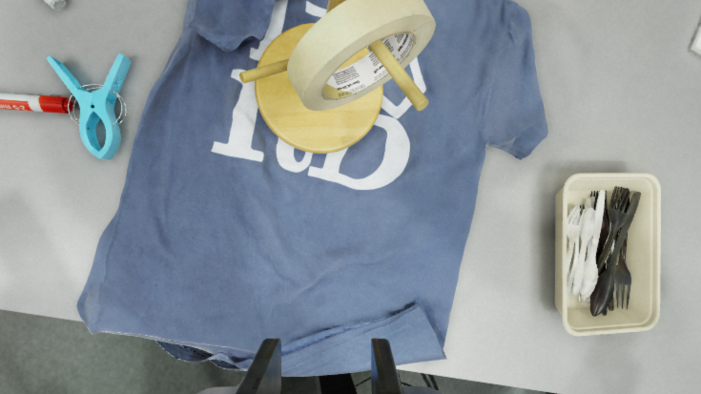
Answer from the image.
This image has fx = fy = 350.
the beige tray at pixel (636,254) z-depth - 0.518 meters
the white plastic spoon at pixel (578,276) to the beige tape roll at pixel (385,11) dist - 0.483 meters
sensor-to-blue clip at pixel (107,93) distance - 0.399 meters
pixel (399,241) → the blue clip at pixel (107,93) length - 0.395 meters
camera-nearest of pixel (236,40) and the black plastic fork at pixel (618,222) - pixel (236,40)
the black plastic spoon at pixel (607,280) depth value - 0.506 meters
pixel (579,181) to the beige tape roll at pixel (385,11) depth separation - 0.275 meters
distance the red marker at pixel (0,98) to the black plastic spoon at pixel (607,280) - 0.796 meters
